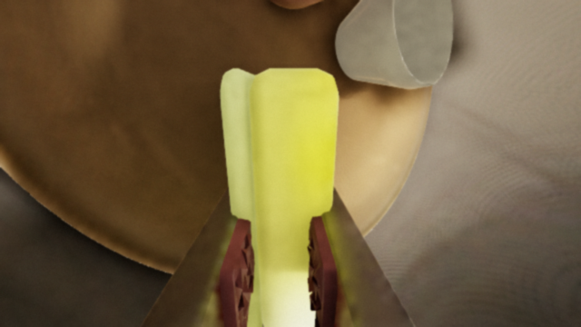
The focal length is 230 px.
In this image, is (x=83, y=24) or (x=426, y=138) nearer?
(x=83, y=24)

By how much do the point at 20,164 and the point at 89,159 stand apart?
1.6 cm

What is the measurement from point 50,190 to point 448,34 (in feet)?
0.680

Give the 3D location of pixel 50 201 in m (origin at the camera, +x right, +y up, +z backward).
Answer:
(-0.067, -0.011, -0.065)

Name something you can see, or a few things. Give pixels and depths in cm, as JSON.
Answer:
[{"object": "small tapered container", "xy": [372, 47], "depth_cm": 12.4}]

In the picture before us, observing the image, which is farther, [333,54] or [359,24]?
[333,54]

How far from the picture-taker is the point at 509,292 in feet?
0.540

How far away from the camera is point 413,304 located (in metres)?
0.189

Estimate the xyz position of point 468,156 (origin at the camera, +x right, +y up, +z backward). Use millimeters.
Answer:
(147, 6, -191)

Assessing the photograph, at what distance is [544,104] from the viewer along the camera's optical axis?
15.8 centimetres

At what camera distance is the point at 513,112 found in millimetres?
170

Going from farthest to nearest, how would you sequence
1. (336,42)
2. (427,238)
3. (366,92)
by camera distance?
(427,238) → (366,92) → (336,42)

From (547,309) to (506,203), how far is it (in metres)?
0.069

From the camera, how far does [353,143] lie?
174 millimetres

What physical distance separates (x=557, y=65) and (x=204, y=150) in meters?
0.223

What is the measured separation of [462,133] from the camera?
0.192 m

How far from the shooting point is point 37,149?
0.214ft

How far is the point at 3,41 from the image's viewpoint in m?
0.063
